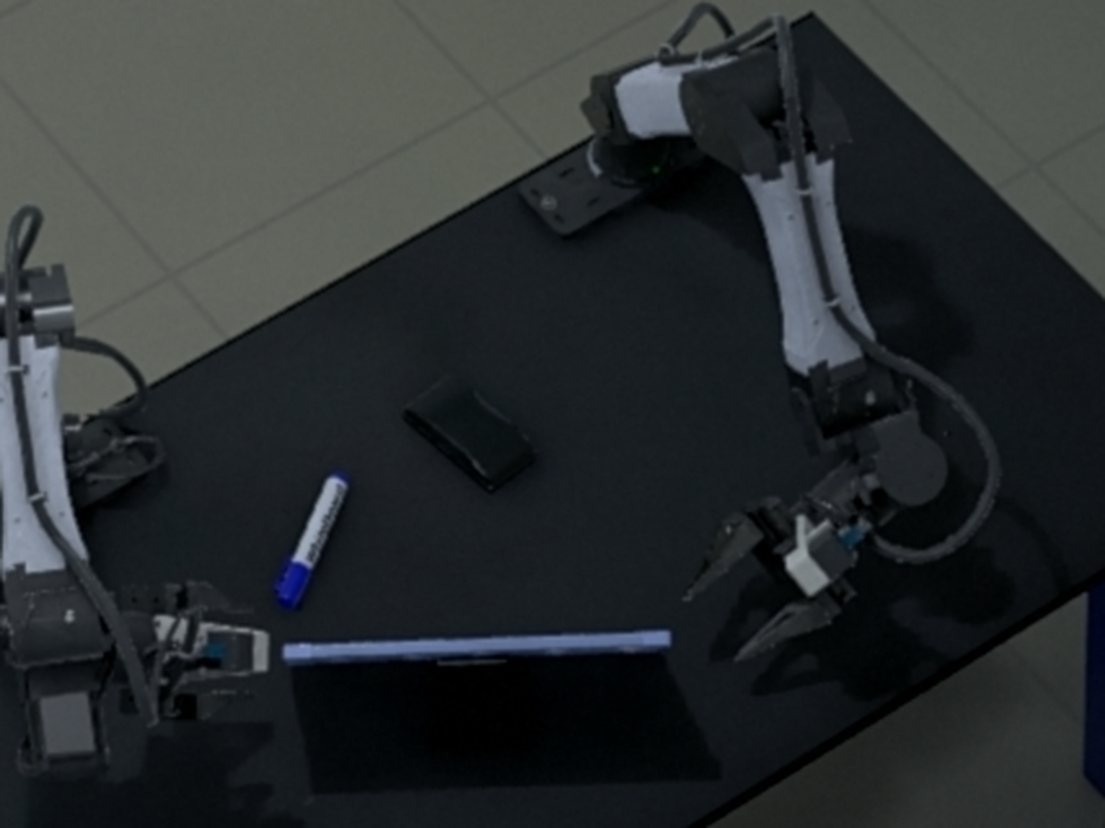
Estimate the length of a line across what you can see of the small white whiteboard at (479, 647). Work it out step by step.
True size ≈ 29.8 cm
Edge pixels: (282, 655), (669, 641)
Size in pixels = √((669 - 282)² + (655 - 641)²) = 387 px
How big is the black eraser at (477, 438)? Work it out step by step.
True size ≈ 10.6 cm
Edge pixels: (424, 393), (517, 473)
Size in pixels = √((517 - 424)² + (473 - 393)²) = 123 px
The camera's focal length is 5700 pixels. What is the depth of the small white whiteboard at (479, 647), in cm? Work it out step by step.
Depth = focal length · true size / size in pixels = 5700 · 29.8 / 387 = 438.9 cm
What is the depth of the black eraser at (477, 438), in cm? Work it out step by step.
Depth = focal length · true size / size in pixels = 5700 · 10.6 / 123 = 491.2 cm
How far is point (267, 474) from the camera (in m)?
4.710
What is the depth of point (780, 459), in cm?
470.5
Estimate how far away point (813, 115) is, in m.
4.476
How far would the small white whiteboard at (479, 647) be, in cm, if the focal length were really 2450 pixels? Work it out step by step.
Depth = focal length · true size / size in pixels = 2450 · 29.8 / 387 = 188.7 cm
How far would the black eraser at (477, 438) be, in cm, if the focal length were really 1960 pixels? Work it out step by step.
Depth = focal length · true size / size in pixels = 1960 · 10.6 / 123 = 168.9 cm
